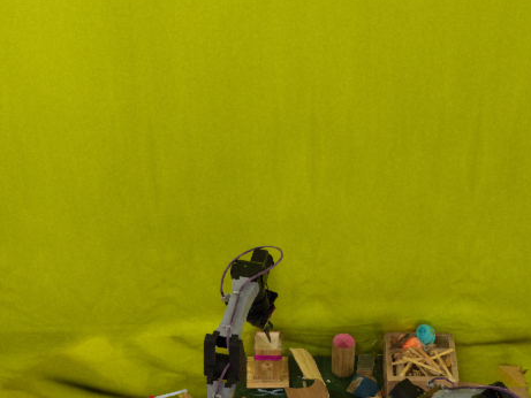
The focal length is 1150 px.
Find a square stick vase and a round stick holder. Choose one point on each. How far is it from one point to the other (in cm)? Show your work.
Square stick vase: at (267, 366), depth: about 315.7 cm
Round stick holder: at (340, 362), depth: about 317.6 cm
Difference in the image plane: about 20.1 cm
Depth difference = 317.6 - 315.7 = 1.9 cm
Straight-line distance = sqrt(difference in the image plane^2 + depth difference^2) = sqrt(20.1^2 + 1.9^2) = 20.2 cm
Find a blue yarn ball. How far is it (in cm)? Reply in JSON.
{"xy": [423, 329], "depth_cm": 315.5}
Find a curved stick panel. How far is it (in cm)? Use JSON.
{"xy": [320, 391], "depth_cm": 311.2}
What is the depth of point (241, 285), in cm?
284.3
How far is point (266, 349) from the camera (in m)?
3.228
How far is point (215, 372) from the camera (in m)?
2.772
